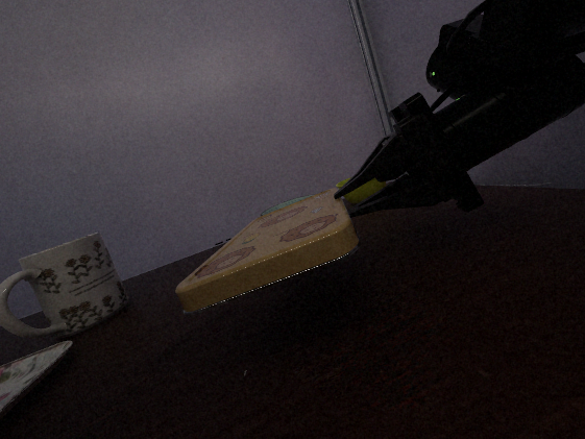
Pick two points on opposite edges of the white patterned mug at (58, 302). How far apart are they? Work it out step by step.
Real size ~ 12.0 cm
Endpoints: (41, 251), (70, 335)
Size in pixels = sqrt((70 - 41)**2 + (335 - 251)**2) = 89 px
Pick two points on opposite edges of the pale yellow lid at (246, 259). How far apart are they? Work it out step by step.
Real size ~ 11.5 cm
Endpoints: (176, 287), (351, 218)
Size in pixels = sqrt((351 - 176)**2 + (287 - 218)**2) = 188 px
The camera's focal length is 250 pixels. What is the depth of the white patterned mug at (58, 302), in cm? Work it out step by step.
Distance from the camera = focal length * real size / size in pixels = 250 * 12.0 / 89 = 33.7 cm
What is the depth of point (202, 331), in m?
0.251
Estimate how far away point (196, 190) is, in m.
0.636
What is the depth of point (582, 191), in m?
0.281
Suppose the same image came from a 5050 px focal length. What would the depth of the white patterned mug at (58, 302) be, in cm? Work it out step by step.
Distance from the camera = focal length * real size / size in pixels = 5050 * 12.0 / 89 = 680.9 cm
